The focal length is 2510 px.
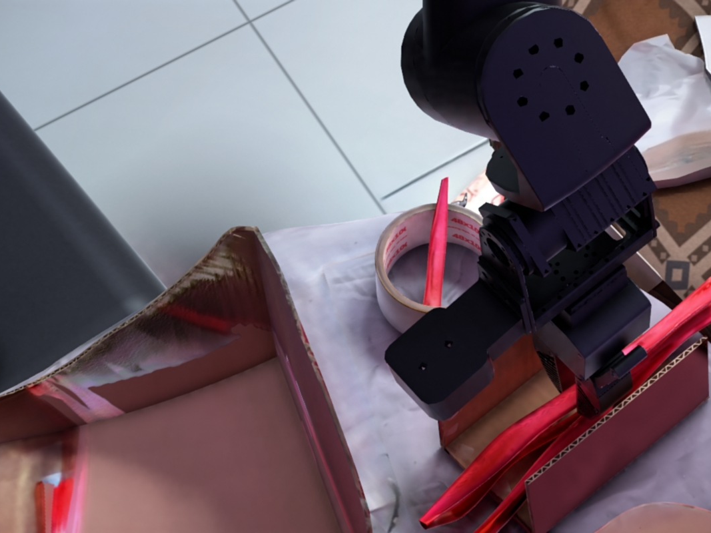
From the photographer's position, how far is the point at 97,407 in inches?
65.22

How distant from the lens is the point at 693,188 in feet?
5.69

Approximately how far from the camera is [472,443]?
163.5 cm

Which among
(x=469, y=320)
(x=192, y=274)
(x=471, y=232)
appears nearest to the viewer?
(x=469, y=320)

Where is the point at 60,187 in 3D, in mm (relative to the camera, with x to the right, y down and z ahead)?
(-249, -67, 2122)

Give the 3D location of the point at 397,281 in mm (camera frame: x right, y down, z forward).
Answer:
(29, 10, 1707)

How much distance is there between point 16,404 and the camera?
1640mm

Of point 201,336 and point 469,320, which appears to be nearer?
point 469,320

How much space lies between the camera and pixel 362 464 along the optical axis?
163.5 centimetres

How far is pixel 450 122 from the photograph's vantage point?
1.38 metres

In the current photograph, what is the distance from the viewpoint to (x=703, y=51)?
1791mm

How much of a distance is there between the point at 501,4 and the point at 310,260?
1.384 feet

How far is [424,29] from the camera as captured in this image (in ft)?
4.49

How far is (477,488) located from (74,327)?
53.5 centimetres

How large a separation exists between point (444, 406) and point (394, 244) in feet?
0.93

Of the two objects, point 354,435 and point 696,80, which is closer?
point 354,435

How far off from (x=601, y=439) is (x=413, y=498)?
5.28 inches
